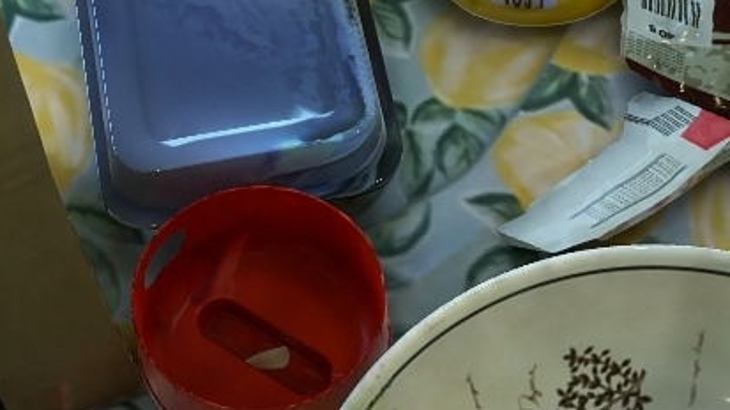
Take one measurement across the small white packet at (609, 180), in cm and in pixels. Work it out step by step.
True span ≈ 12.1 cm
Edges: (518, 247), (705, 111)
Span in the image = √((705 - 518)² + (247 - 111)²) = 231 px
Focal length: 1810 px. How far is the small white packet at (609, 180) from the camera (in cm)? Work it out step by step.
Distance from the camera = focal length × true span / span in the image = 1810 × 12.1 / 231 = 94.8 cm
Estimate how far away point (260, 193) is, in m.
0.874
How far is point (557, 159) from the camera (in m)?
0.939
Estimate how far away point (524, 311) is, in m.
0.838
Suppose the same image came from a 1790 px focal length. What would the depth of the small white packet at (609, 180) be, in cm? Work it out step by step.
Distance from the camera = focal length × true span / span in the image = 1790 × 12.1 / 231 = 93.8 cm
